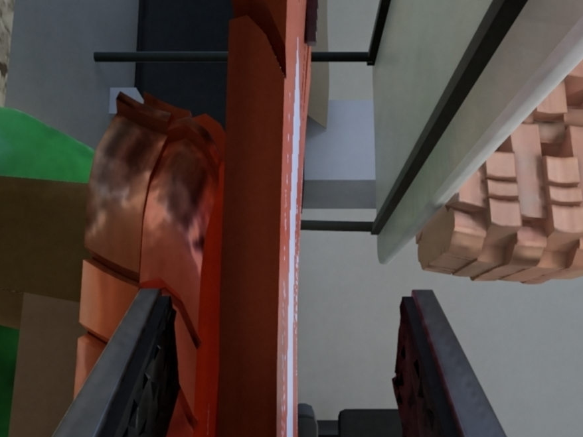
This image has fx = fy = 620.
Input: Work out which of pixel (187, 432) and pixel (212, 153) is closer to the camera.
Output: Pixel (187, 432).
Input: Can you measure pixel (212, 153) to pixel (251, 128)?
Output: Roughly 133 millimetres.
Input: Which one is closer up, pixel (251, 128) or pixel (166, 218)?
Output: Pixel (251, 128).
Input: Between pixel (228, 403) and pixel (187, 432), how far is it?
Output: Roughly 100 millimetres.
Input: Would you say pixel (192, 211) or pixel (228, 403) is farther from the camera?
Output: Pixel (192, 211).
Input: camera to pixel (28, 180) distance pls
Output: Roughly 296 millimetres.
